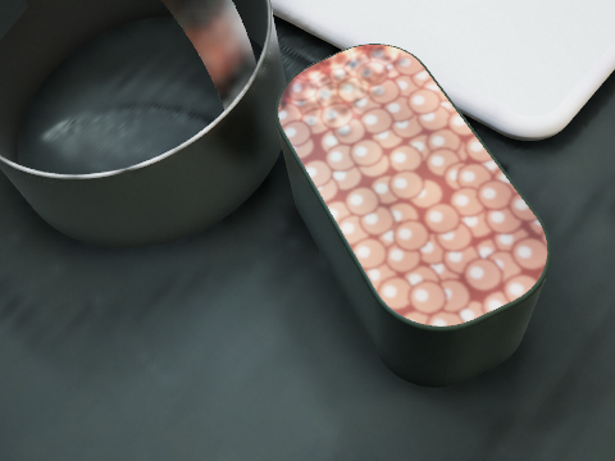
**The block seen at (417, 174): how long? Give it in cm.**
approximately 6.8 cm

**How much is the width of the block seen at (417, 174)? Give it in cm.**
approximately 4.0 cm

